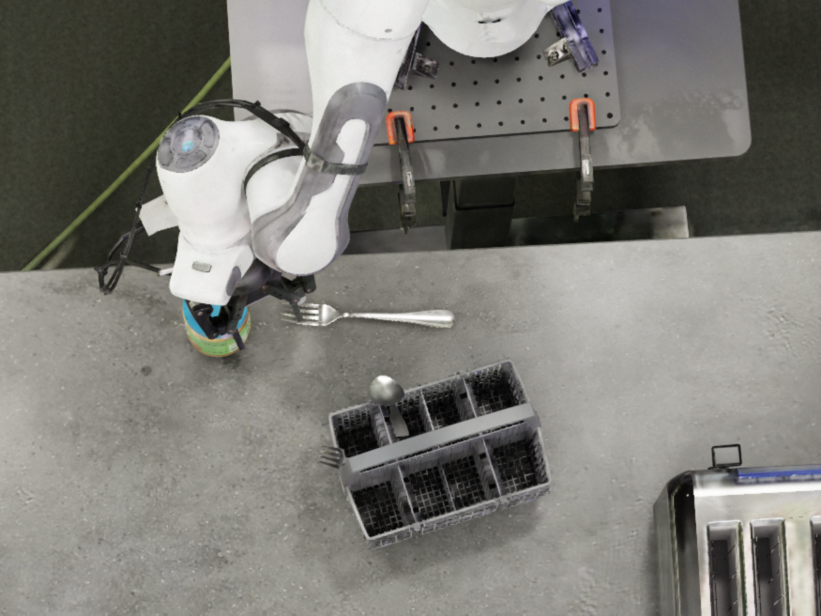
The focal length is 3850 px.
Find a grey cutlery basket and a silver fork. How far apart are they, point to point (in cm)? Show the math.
Grey cutlery basket: at (372, 411), depth ~ 433.6 cm
Silver fork: at (432, 316), depth ~ 442.9 cm
Offset across the image ~ 12.4 cm
Depth offset = 442.9 - 433.6 = 9.3 cm
Distance = sqrt(offset across the image**2 + depth offset**2) = sqrt(12.4**2 + 9.3**2) = 15.5 cm
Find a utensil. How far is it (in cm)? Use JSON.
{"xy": [384, 388], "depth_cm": 424.7}
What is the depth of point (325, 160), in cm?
386.6
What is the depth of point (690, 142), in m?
4.485
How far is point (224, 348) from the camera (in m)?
4.370
